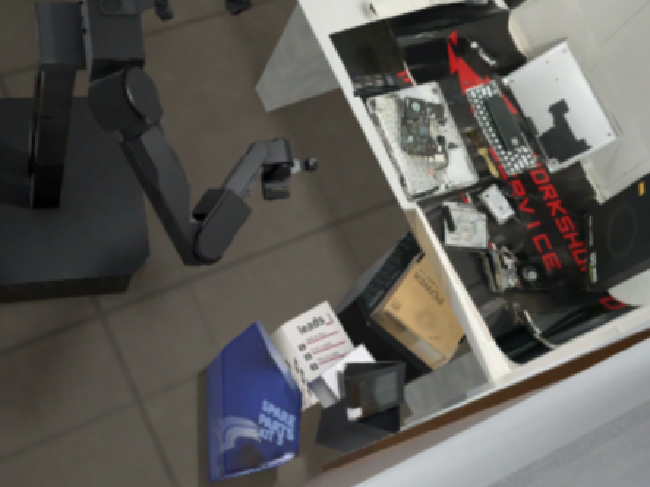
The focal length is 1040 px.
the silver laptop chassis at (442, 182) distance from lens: 299 centimetres.
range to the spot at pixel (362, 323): 318 centimetres.
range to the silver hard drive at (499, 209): 302 centimetres.
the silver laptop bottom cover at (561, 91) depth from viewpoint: 310 centimetres.
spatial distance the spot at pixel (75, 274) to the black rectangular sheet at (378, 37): 115 centimetres.
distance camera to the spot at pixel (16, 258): 309 centimetres.
